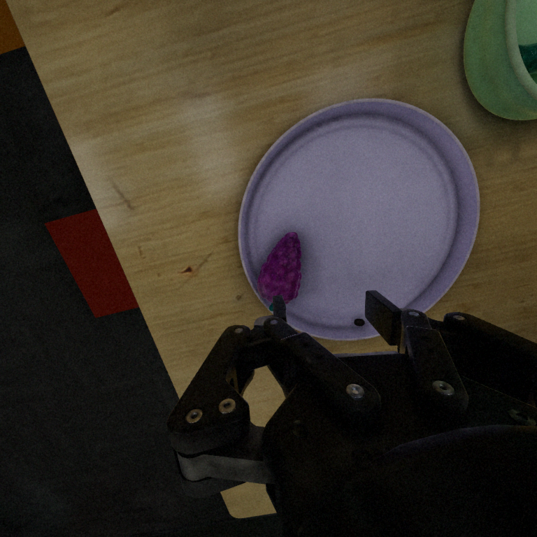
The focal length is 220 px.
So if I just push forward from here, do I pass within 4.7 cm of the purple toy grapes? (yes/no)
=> yes
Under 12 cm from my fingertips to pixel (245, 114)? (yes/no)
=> no
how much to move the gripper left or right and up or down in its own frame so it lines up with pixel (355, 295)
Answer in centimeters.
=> 6.4 cm right, 3.4 cm down
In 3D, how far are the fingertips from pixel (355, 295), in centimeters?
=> 11.9 cm
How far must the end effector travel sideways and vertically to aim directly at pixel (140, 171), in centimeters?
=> 17.4 cm left, 10.5 cm up
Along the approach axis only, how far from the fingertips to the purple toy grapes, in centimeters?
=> 5.8 cm
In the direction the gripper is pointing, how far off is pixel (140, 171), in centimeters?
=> 9.2 cm
